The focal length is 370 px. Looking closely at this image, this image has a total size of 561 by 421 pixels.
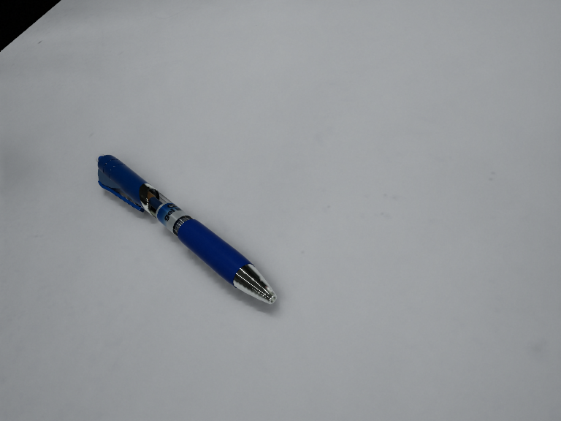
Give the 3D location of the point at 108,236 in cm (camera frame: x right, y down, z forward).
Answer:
(-8.6, 1.3, 18.5)

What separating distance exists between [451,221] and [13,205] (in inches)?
9.58

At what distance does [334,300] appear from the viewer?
132 mm

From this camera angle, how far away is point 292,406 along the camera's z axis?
11.6 centimetres

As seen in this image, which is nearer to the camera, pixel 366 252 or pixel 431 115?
pixel 366 252

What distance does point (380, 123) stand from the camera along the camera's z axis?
17.7cm

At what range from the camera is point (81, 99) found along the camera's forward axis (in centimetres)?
28.3

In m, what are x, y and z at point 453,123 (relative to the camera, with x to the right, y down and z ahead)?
(0.077, -0.038, 0.164)

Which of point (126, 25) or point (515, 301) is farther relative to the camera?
point (126, 25)

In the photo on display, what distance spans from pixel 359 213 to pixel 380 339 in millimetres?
51

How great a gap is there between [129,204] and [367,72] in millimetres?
144

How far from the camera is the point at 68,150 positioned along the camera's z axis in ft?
0.80

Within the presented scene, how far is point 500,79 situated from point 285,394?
0.543 feet

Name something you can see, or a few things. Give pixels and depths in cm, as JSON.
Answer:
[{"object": "blue click pen", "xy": [222, 257], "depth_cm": 14.3}]

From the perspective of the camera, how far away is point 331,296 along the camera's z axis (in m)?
0.13

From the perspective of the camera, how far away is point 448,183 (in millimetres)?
147

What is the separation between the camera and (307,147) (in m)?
0.18

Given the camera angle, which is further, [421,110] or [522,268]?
[421,110]
